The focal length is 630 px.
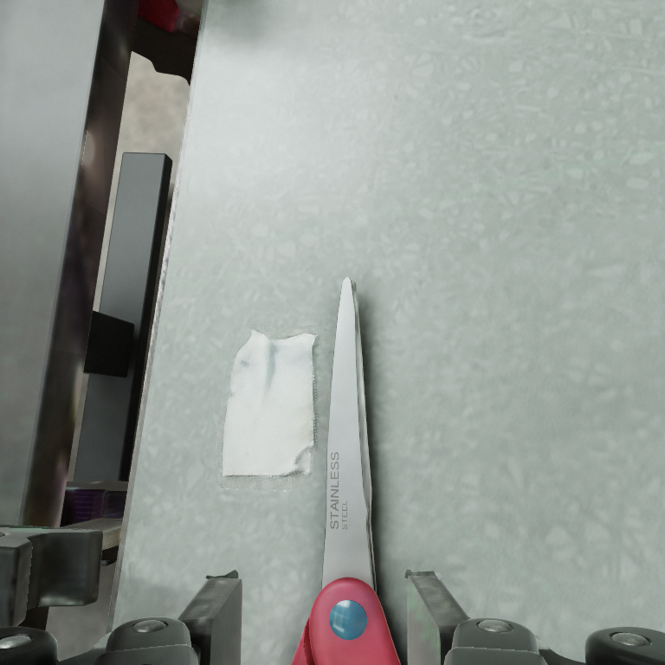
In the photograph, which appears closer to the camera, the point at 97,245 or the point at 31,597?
the point at 31,597

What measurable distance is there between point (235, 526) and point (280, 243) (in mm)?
82

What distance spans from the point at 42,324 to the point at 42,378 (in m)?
0.016

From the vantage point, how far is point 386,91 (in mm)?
187

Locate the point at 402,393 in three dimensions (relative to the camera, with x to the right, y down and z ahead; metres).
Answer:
(0.019, 0.017, 0.174)

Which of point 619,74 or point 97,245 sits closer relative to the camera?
point 619,74

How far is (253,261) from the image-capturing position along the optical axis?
18.6 centimetres

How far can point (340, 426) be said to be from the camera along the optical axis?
0.551 feet

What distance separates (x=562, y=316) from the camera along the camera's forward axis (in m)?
0.170

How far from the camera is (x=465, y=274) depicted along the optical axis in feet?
0.577

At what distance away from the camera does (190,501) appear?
0.179m

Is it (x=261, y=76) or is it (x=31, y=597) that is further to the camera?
(x=261, y=76)

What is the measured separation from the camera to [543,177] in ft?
0.578

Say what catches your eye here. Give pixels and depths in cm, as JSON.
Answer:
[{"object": "red scissors", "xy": [352, 603], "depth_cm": 15.8}]

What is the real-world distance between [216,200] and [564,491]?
12.8cm

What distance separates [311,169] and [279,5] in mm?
55

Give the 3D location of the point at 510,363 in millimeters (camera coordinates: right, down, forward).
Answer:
(48, 8, 171)

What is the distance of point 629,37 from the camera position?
178 mm
